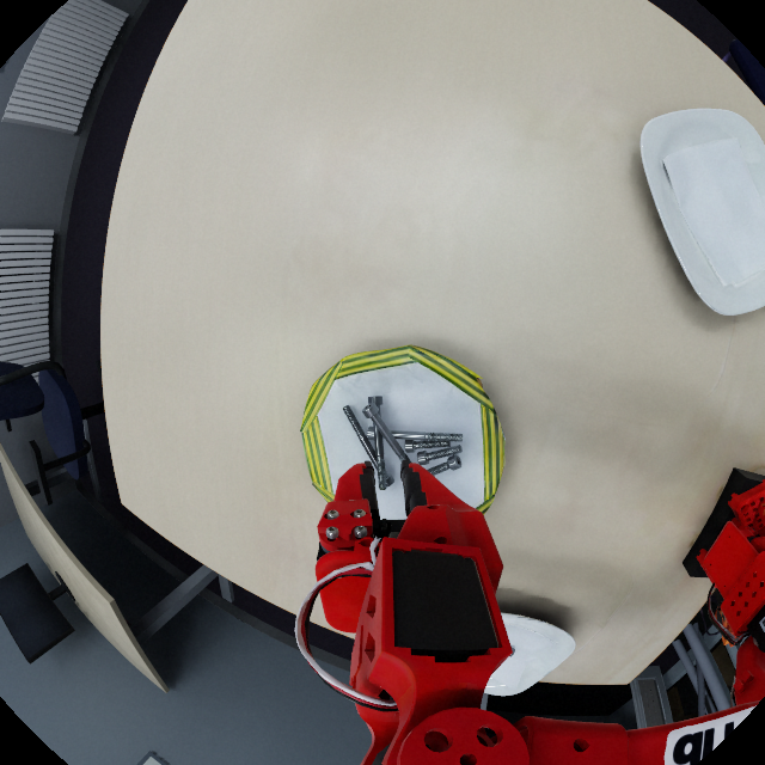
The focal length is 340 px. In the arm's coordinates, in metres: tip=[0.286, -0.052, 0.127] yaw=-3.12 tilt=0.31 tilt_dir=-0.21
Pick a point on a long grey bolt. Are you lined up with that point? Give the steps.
Long grey bolt: at (396, 447)
Where the gripper would land: (394, 439)
Error right in the picture ~ 0.005 m
Error up in the picture ~ -0.001 m
Picture right, in the arm's axes = (cos(yaw), sin(yaw)) = (cos(-3.12), sin(-3.12)) = (-1.000, -0.022)
Picture up, in the arm's axes = (-sin(yaw), cos(yaw)) = (0.022, -1.000)
Move = error right * picture right + error up * picture up = 0.005 * (-1.000, -0.022) + (-0.001) * (0.022, -1.000) = (-0.005, 0.001) m
New position = tip + move = (0.286, -0.052) + (-0.005, 0.001) = (0.281, -0.051) m
Length of the move = sqrt((-0.005)**2 + 0.001**2) = 0.005 m
Lined up (within 0.02 m)? 0.005 < 0.02, so yes
